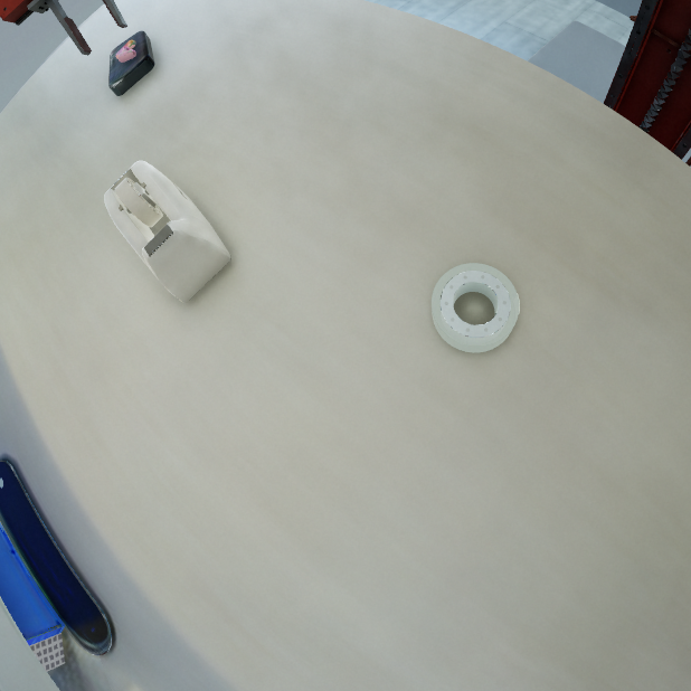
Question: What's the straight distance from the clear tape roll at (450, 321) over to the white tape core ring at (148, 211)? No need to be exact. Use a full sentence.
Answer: The real-world distance between the clear tape roll at (450, 321) and the white tape core ring at (148, 211) is approximately 21 centimetres.

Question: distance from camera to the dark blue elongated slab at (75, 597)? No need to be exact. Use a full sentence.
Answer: The z-distance from the camera to the dark blue elongated slab at (75, 597) is 25 centimetres.

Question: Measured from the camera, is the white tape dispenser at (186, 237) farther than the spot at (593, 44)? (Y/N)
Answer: N

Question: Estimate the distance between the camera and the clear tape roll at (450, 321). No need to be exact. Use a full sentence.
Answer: By my estimate, the clear tape roll at (450, 321) is 22 centimetres from the camera.

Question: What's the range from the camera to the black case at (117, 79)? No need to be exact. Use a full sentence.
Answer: The black case at (117, 79) is at a depth of 36 centimetres.

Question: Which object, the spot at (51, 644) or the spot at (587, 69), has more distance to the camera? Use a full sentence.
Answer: Of the spot at (51, 644) and the spot at (587, 69), the more remote from the camera is the spot at (587, 69).

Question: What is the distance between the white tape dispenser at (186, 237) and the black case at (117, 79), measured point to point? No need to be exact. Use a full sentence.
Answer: Going straight from the white tape dispenser at (186, 237) to the black case at (117, 79) covers 31 centimetres.

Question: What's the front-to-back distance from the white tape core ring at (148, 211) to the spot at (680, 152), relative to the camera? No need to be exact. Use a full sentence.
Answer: Seen from the camera, the spot at (680, 152) lies further off than the white tape core ring at (148, 211) by about 14 centimetres.

